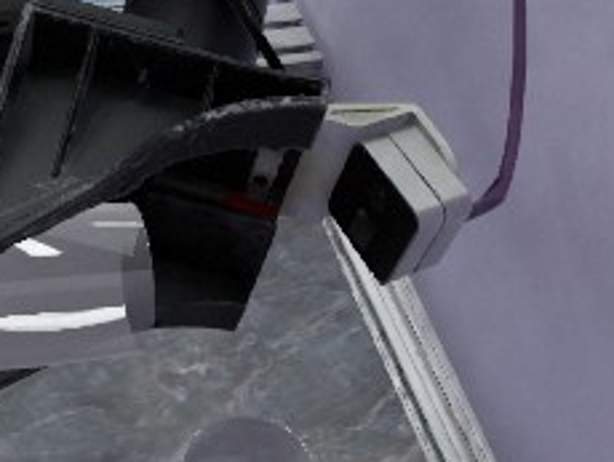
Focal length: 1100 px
- shallower of the point at column 145, row 145 and the point at column 332, row 313: The point at column 145, row 145.
- real distance the point at column 145, row 145 to the point at column 332, row 313: 444 mm.
- lens-to-point at column 601, row 407 distance: 652 mm.
- range to the point at column 302, row 279: 776 mm.
- farther object (the point at column 262, row 105 | the point at column 116, row 449): The point at column 116, row 449.
